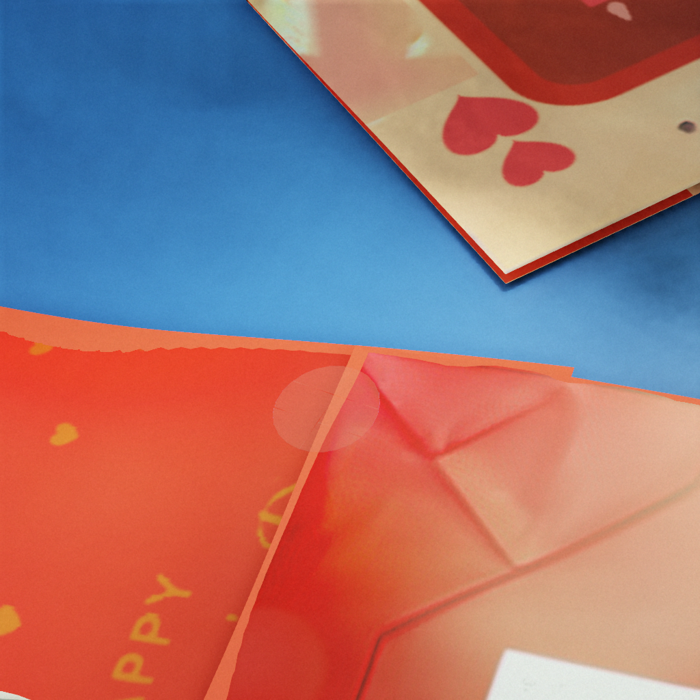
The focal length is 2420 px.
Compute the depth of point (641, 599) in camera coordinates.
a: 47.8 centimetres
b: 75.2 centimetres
a
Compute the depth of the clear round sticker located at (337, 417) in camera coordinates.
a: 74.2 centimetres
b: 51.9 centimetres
b
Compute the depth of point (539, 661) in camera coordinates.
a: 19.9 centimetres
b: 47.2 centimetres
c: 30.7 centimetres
b
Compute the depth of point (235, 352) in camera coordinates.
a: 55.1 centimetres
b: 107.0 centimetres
a
